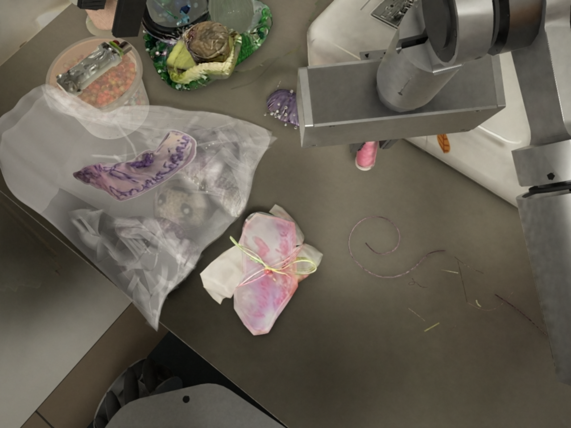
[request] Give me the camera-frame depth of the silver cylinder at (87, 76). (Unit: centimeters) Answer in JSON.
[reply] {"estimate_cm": 66.3}
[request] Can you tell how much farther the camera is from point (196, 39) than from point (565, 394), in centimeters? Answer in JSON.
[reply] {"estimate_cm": 16.5}
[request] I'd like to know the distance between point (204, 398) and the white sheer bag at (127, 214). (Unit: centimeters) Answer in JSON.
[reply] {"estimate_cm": 50.8}
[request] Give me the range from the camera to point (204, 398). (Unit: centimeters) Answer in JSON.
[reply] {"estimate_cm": 102.2}
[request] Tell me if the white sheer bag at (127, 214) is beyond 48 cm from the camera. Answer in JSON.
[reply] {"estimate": true}
